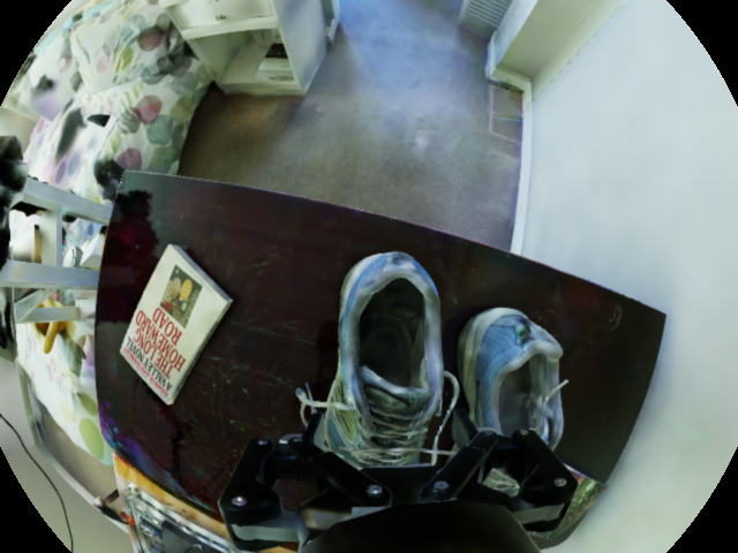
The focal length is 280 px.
> Please tell me whether the surface at x=575, y=154 or the surface at x=205, y=62 is farther from the camera.
The surface at x=205, y=62.
> Checking: how far is the surface at x=447, y=183 from my camera right now?
1.068 m.
> please estimate depth for the surface at x=281, y=143
1.074 m.
> Give me the depth of the surface at x=73, y=383.
0.656 m.
> So how far is the surface at x=205, y=62 from the surface at x=447, y=183?
1.194 m.
> Does the surface at x=208, y=403 fall at a range of less than 0.51 m from the camera?
Yep.
> From the camera, how far is the surface at x=121, y=224?
0.289 m.
> Work out how far the surface at x=281, y=143 is from the surface at x=73, y=383.
1.441 m.
